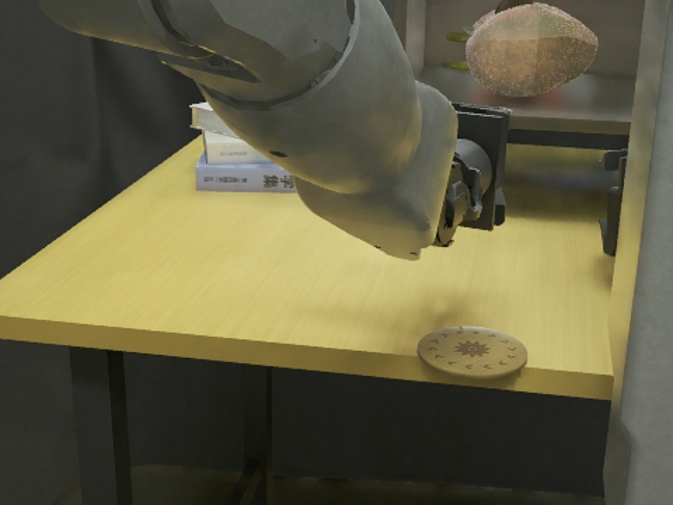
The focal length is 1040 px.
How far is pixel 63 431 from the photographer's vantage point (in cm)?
195.1

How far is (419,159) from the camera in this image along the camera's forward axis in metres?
0.654

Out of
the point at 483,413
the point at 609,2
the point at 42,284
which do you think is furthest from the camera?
the point at 483,413

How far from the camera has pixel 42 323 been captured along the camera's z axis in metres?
0.976

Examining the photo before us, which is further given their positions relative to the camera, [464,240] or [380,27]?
[464,240]

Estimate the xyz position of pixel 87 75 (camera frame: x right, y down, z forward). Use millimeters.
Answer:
(-407, -290, 1710)

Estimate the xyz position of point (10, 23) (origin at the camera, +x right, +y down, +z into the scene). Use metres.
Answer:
(-0.501, -0.353, 1.615)

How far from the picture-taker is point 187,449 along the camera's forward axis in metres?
2.096

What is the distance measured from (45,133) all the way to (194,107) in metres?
0.353

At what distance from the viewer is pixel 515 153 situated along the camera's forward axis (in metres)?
1.565

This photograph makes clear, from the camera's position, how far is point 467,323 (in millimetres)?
978

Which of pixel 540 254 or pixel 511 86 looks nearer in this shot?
pixel 540 254

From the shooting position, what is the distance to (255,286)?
3.464 ft

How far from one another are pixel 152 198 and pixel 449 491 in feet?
3.299

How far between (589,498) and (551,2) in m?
1.030

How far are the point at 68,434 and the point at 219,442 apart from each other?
0.295m

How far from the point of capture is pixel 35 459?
6.151ft

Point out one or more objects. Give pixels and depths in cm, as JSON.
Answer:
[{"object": "blue book", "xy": [248, 173], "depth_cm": 134.9}, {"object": "round cork coaster", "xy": [456, 352], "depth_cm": 90.7}, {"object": "peach plush", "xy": [526, 52], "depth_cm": 123.7}]
